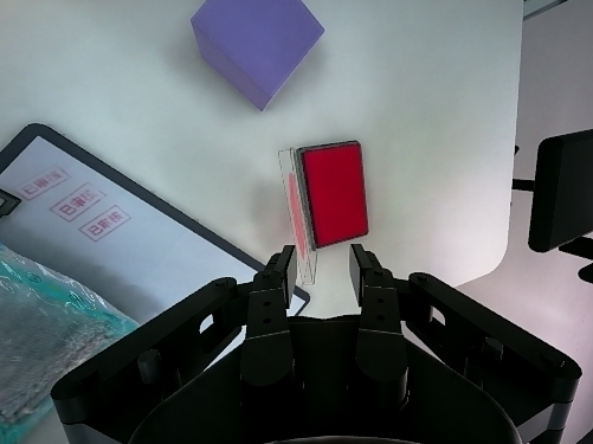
Prompt: I need the approach-axis distance from the fingertips to the purple cube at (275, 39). Answer in a sentence.
Response: The forward distance from the fingertips along the approach axis to the purple cube is 0.070m.

Prompt: Could you tell me how far to the left or right the purple cube is from the fingers? Answer in a sentence.
Response: Seen from the wrist camera, the purple cube is offset from the fingertips by 0.034m to the left.

Prompt: So is the spot at (129, 153) left of the fingers, or right of them? Answer in a sentence.
Response: Relative to my fingers, the spot at (129, 153) is on my left.

Prompt: to reach the spot at (32, 190) do the jaws go right?
Response: No.

